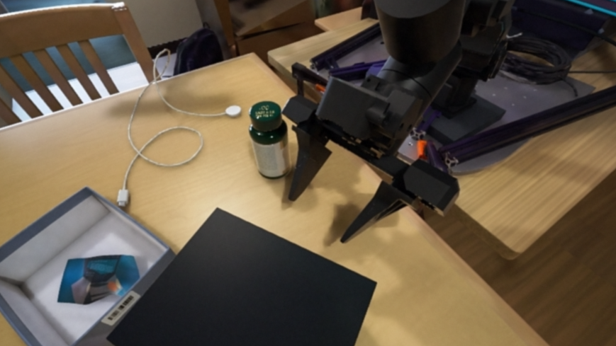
| which farther the green bottle at (278, 157) vs the black box at (281, 295) | the green bottle |
| line length the snack bar wrapper at (93, 282) to the green bottle at (278, 157) | 10.0 inches |
| d(the spot at pixel (468, 66), the white cable at (235, 112)) | 15.1 inches |
| closer one (the chair at (28, 34), the white cable at (235, 112)) | the white cable |
| the snack bar wrapper at (93, 282) observed depth | 11.6 inches |
